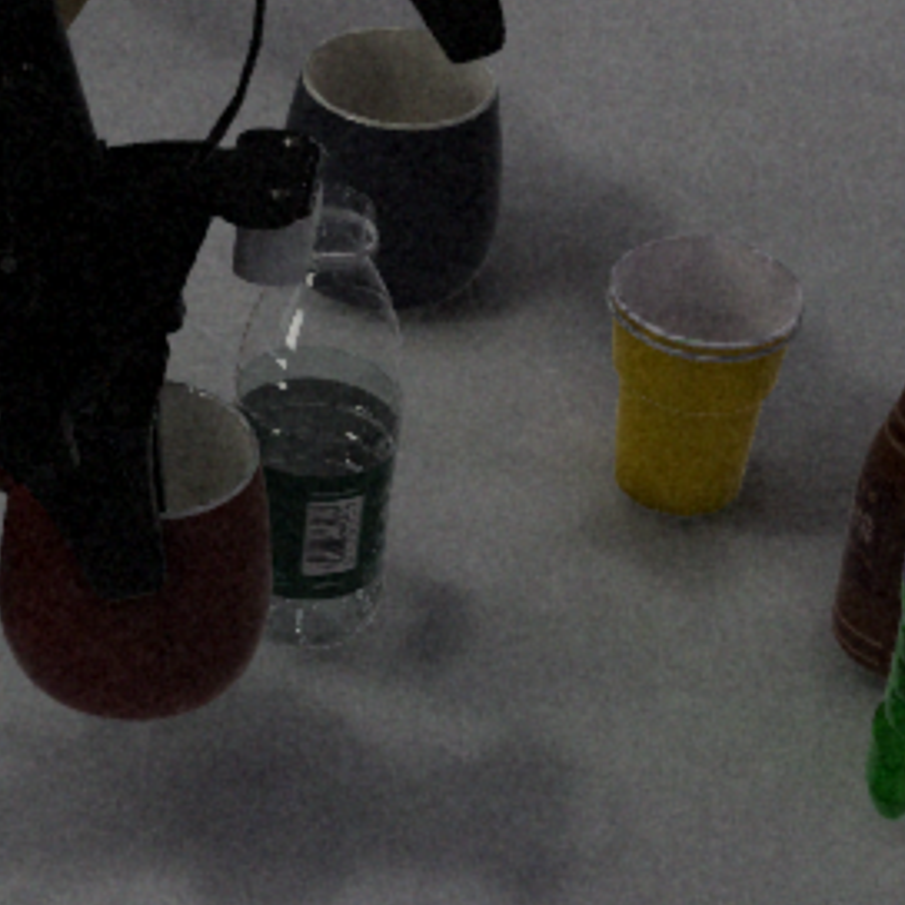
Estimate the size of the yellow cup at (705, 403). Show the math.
Actual size: about 10.4 cm
Edges: (705, 237), (705, 511)
Size in pixels = 511 - 237 = 274 px
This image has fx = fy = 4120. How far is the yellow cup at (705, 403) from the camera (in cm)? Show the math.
Depth = focal length * actual size / size in pixels = 4120 * 10.4 / 274 = 156.4 cm
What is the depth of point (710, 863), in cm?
141.5
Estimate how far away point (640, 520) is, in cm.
156.6
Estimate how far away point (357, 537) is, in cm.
146.1
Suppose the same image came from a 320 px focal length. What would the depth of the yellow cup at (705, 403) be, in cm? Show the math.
Depth = focal length * actual size / size in pixels = 320 * 10.4 / 274 = 12.1 cm
